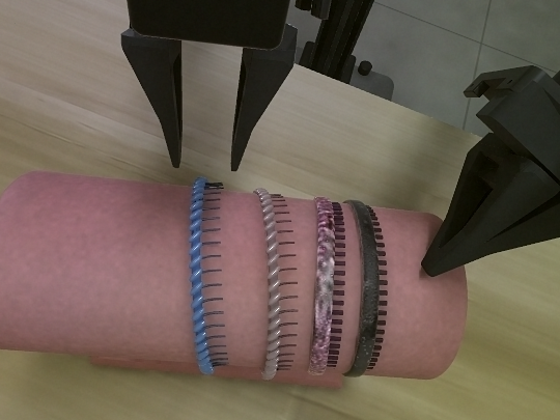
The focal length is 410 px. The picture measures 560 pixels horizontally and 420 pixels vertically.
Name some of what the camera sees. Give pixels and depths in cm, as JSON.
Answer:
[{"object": "black toothed headband", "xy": [371, 307], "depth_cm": 22.6}, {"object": "blue headband", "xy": [203, 360], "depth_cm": 23.1}, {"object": "mottled pink headband", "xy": [327, 212], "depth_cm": 24.8}, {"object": "silver comb headband", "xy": [272, 277], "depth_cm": 22.1}]

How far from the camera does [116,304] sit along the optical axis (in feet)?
0.711

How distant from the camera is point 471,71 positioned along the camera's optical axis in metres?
1.628

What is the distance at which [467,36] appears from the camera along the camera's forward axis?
1.700 m

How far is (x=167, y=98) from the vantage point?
0.191 metres

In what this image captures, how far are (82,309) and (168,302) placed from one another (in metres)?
0.046

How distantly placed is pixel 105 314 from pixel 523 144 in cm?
22.2

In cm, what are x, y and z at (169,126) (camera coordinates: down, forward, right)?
(-4.3, 20.5, -5.6)

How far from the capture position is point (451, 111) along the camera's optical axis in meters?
1.533

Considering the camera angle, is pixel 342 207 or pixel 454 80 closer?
pixel 342 207

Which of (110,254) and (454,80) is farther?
(454,80)

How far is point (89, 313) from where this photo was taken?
0.711 ft

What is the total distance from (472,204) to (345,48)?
896 mm

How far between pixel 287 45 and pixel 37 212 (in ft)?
0.528

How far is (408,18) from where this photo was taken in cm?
169.2

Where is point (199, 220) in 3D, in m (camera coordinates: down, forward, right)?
(0.006, 0.226, -0.045)

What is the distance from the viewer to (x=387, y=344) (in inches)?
9.37

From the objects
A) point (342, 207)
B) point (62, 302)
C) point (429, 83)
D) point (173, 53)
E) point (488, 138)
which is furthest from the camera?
point (429, 83)
